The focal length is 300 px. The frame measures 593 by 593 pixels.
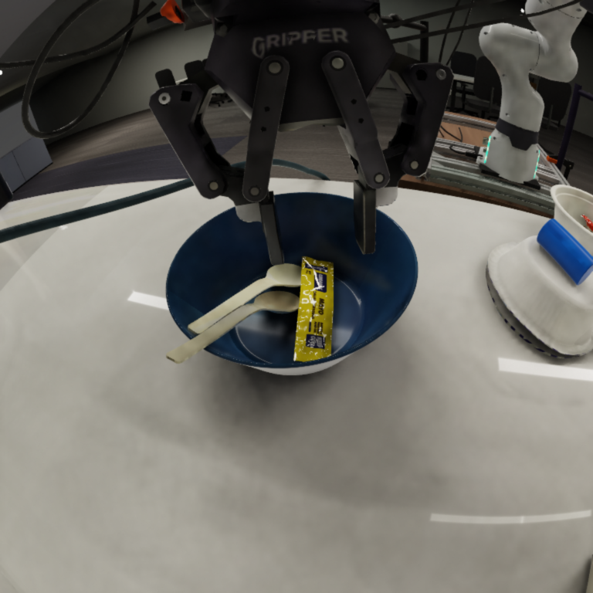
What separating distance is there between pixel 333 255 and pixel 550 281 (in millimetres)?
199

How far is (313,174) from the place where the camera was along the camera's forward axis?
15.83 inches

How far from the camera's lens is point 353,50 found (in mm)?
96

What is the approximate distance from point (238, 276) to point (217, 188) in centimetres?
14.4

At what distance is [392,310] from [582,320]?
0.609 ft

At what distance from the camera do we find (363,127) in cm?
11.3

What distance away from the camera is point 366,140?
118 mm

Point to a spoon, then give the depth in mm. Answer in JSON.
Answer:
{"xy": [285, 306], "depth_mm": 254}

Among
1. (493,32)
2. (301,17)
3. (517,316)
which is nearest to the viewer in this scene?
(301,17)

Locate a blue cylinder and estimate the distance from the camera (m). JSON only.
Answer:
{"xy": [577, 256], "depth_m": 0.178}

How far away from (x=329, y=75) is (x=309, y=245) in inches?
7.30

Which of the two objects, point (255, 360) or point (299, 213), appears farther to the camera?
point (299, 213)

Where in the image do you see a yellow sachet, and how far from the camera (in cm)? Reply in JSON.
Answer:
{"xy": [316, 278], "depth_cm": 25.9}

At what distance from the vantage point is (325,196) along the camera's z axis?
0.843 ft

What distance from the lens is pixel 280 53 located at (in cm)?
9.7

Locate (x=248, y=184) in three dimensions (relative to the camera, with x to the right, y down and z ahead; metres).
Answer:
(-0.022, -0.051, 0.131)

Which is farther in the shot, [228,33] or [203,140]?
[203,140]

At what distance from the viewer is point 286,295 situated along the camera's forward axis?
264 mm

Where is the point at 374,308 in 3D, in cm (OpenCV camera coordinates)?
(6.0, 0.9, 22.7)

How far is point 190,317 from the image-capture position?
0.639ft
